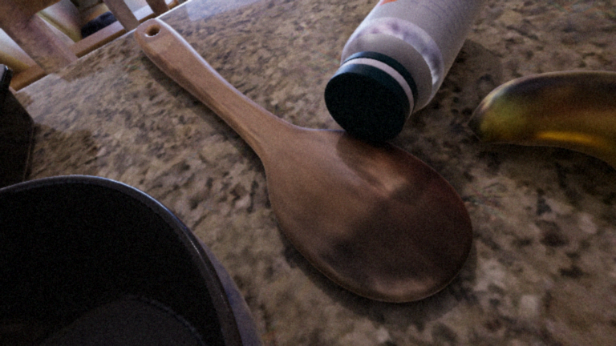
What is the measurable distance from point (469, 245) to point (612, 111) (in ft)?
0.224

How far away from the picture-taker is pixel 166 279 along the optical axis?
13.1cm

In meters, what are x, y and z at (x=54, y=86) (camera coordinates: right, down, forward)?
(-0.246, -0.084, 0.296)

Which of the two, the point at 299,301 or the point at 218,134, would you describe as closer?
the point at 299,301

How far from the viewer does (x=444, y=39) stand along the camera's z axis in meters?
0.133

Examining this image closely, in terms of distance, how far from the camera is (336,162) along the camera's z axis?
142 millimetres

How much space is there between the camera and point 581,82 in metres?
0.115

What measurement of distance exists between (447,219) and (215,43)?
0.235 metres

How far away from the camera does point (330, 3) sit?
252 millimetres

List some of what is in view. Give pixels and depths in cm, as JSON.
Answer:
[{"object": "white container", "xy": [412, 37], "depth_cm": 12.5}, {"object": "wooden utensil", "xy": [399, 222], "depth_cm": 12.2}]

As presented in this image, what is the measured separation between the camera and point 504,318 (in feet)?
0.356

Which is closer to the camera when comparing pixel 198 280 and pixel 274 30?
pixel 198 280

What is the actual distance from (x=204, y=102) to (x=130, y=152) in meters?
0.063

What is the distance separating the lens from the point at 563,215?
0.400 feet

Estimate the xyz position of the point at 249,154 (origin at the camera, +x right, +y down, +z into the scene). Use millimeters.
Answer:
(-35, -11, 182)

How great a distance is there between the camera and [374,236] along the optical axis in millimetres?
122

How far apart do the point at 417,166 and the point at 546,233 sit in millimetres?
55

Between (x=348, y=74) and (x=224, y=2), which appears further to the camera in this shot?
(x=224, y=2)
